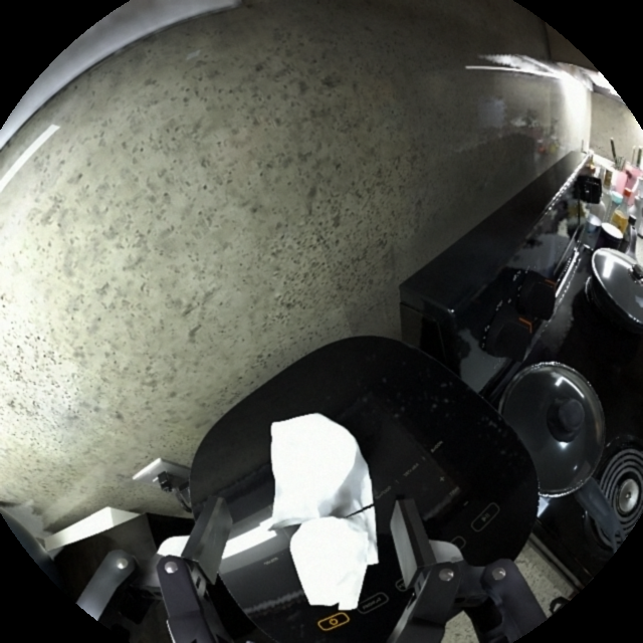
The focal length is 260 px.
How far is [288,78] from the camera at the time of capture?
119mm

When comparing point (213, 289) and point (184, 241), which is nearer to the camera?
point (184, 241)

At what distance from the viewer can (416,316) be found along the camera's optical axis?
0.213 m

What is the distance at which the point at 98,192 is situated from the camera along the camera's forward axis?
10.0 centimetres

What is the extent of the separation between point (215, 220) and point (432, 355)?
8.44 inches

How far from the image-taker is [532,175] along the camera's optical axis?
0.383 m

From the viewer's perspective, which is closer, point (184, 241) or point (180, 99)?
point (180, 99)

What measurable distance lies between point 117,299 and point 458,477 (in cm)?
26.7

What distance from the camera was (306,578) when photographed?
0.112 metres

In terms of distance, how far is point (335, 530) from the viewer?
0.127m

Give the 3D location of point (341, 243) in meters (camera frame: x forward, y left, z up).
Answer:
(0.225, -0.018, 0.070)

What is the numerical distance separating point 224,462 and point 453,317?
0.218m

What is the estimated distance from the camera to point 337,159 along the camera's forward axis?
0.175 meters

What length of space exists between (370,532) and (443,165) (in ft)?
1.160

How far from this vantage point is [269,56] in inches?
4.03

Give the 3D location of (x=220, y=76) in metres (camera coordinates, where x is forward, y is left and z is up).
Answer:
(0.098, 0.062, 0.150)
